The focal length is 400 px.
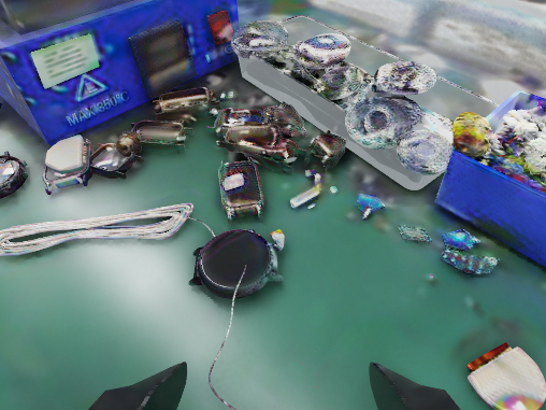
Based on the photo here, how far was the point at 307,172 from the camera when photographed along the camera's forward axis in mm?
302

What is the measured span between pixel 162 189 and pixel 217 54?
0.568 feet

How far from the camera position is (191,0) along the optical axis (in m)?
0.346

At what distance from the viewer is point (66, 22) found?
298 millimetres

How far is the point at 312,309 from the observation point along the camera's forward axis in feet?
0.756

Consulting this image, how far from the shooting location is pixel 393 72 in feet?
1.078

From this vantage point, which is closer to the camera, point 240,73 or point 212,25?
point 212,25

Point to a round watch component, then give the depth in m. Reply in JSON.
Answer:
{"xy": [396, 79], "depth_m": 0.320}

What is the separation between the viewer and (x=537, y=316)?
0.729ft

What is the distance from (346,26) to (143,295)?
15.71 inches

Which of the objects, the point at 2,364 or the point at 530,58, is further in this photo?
the point at 530,58

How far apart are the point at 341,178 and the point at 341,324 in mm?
117

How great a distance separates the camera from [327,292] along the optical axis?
237 mm

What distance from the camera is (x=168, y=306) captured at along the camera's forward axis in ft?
0.771

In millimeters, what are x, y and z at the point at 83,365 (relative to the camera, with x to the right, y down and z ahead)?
(-97, 82, 214)

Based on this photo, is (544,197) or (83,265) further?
(83,265)

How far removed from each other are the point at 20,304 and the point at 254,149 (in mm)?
176

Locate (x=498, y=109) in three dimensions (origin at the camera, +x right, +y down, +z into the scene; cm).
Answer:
(15.9, -6.7, 27.5)
